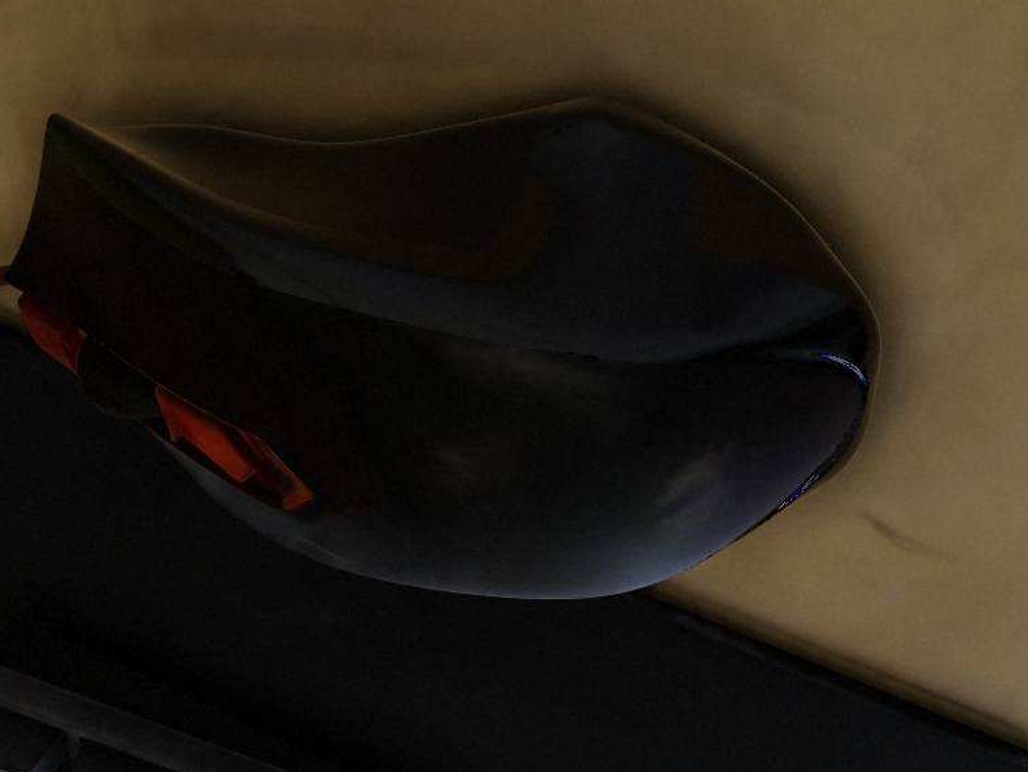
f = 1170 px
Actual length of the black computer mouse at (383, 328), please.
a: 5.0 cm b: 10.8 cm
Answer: b
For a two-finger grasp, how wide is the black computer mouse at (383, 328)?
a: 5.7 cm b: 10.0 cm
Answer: a
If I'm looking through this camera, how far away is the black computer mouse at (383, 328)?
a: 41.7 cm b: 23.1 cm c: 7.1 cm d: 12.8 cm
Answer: d
